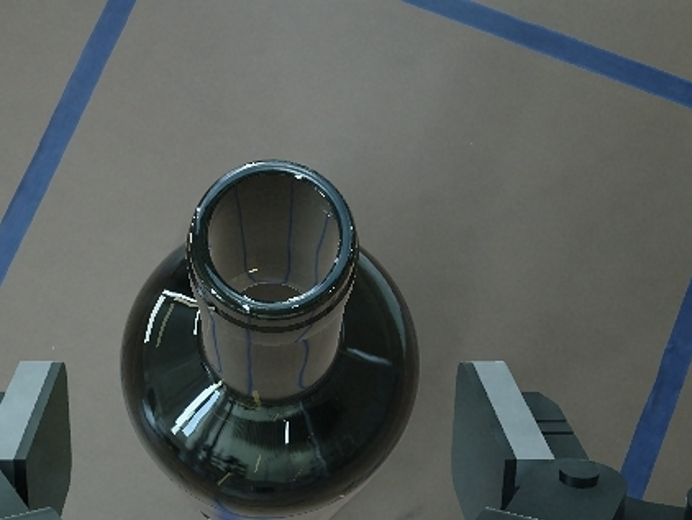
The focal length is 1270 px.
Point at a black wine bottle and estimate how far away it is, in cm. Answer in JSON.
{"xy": [295, 351], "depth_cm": 23.0}
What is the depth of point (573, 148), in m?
0.47
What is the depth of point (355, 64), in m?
0.48
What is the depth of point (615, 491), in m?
0.16
